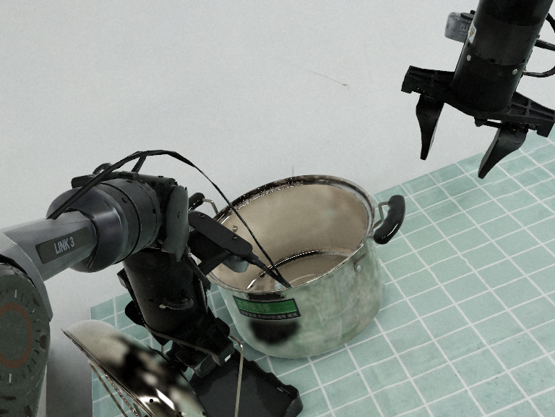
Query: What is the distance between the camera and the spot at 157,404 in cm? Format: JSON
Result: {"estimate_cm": 58.9}
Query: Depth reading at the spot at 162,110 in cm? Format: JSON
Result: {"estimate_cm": 90.0}
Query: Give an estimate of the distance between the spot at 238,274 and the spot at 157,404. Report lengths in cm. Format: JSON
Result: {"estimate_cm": 34.8}
